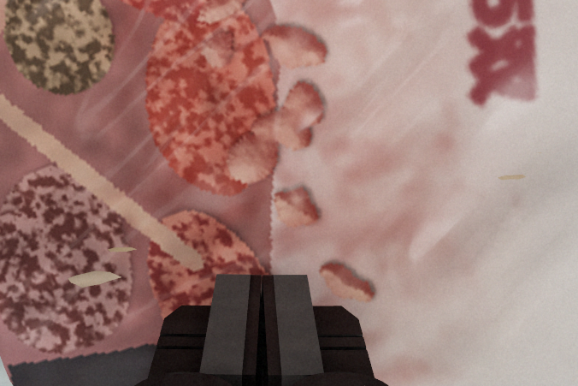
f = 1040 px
Using the gripper's own axes, the move from the fingertips to the surface at (362,170) is 1.6 cm to the right, 2.3 cm up and 1.8 cm forward.
